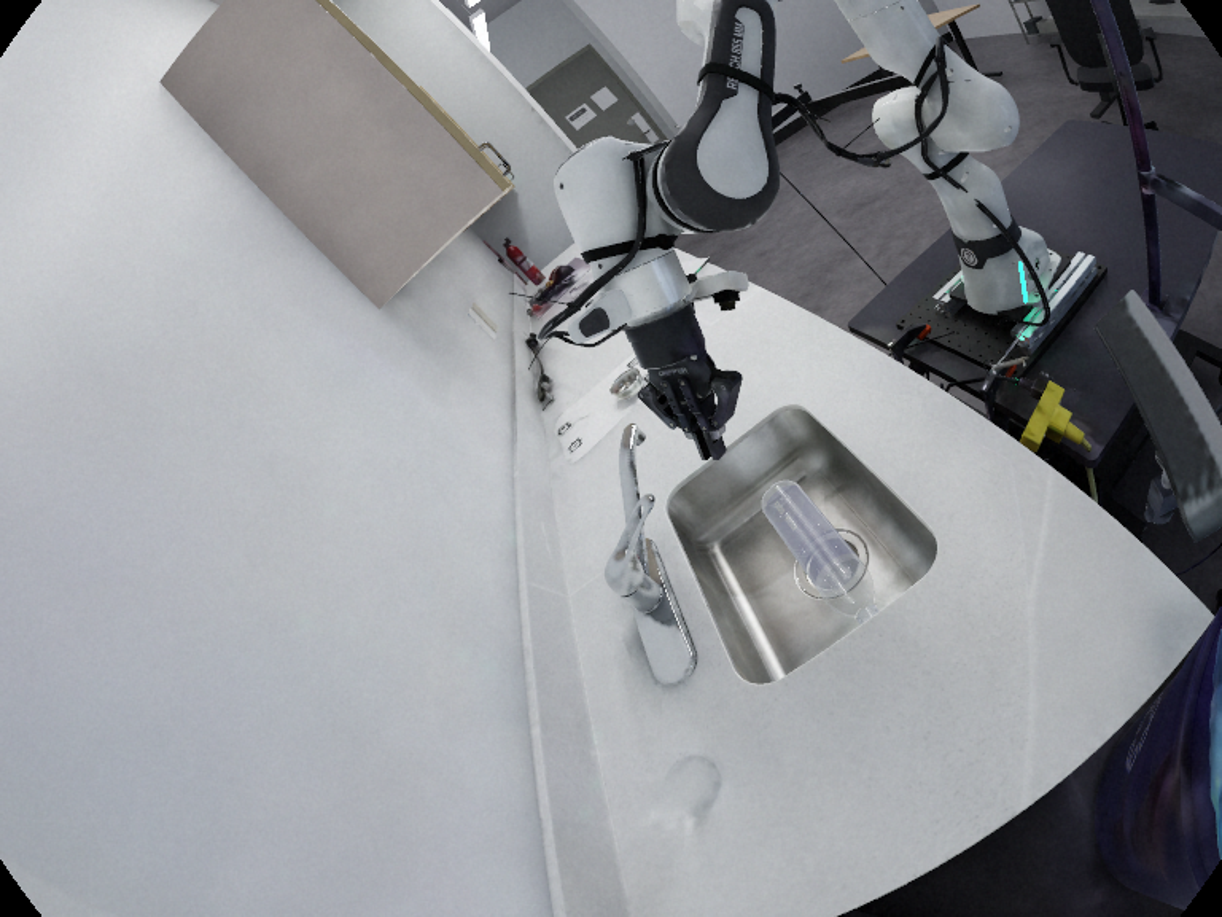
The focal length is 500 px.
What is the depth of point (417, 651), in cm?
44.8
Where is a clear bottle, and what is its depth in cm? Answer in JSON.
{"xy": [796, 513], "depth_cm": 69.6}
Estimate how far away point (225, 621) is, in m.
0.284
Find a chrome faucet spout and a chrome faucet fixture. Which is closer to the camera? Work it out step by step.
Chrome faucet spout: pixel (626, 460), depth ≈ 67.0 cm
Chrome faucet fixture: pixel (667, 661), depth ≈ 56.5 cm
Comparison: 56.5 < 67.0
Closer to the camera: chrome faucet fixture
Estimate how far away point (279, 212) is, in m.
0.730
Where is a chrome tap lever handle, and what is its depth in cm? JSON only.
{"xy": [630, 569], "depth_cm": 58.7}
